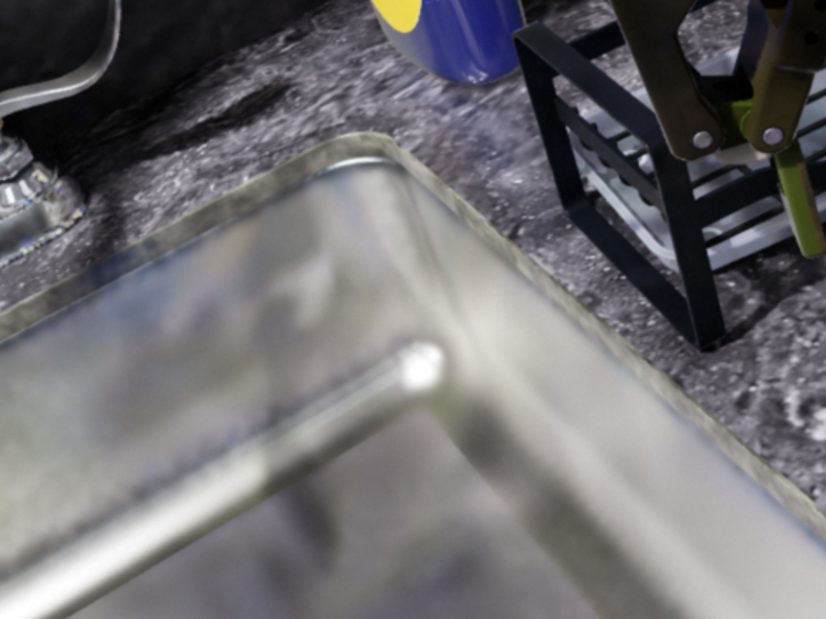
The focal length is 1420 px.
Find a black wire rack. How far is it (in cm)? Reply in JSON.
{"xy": [672, 193], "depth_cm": 44.2}
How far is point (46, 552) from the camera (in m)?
0.705
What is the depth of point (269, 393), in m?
0.724
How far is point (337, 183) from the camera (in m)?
0.690
